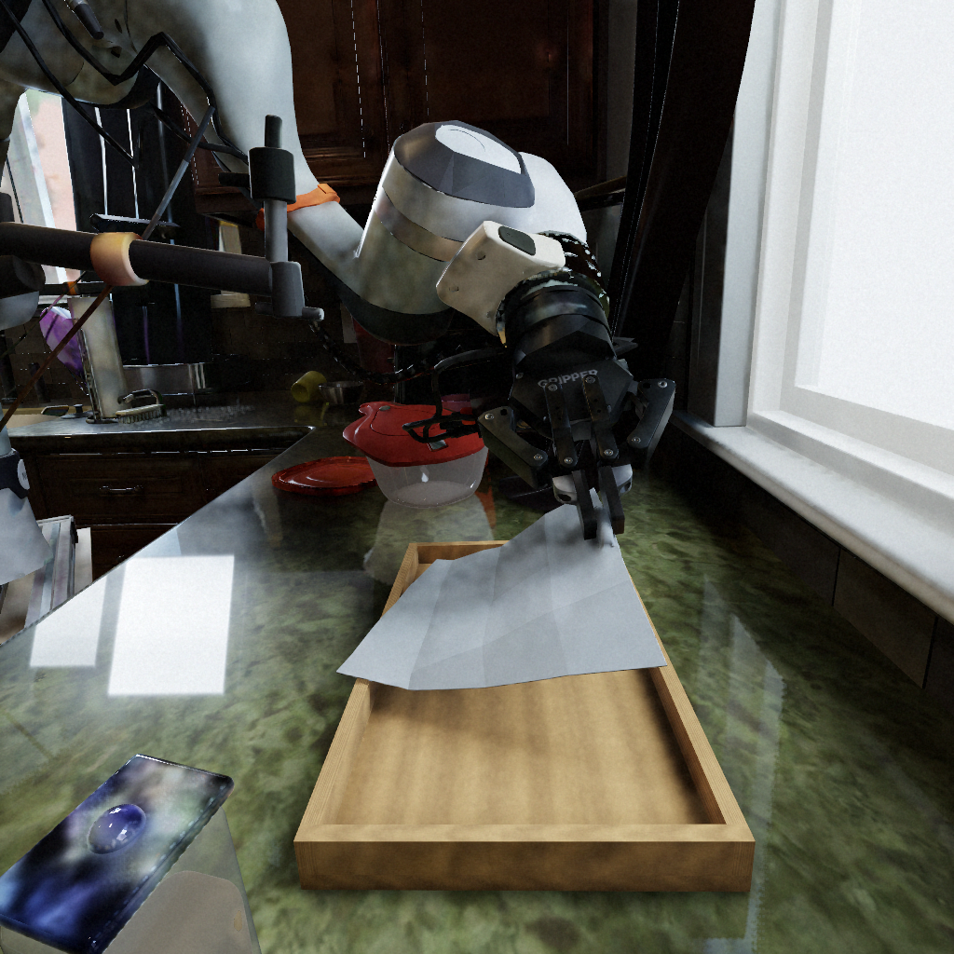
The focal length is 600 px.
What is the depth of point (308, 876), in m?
0.242
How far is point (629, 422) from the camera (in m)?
0.608
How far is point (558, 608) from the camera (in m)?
0.317
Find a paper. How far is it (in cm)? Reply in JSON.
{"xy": [574, 623], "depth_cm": 30.5}
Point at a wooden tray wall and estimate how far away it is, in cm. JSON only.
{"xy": [680, 851], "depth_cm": 23.1}
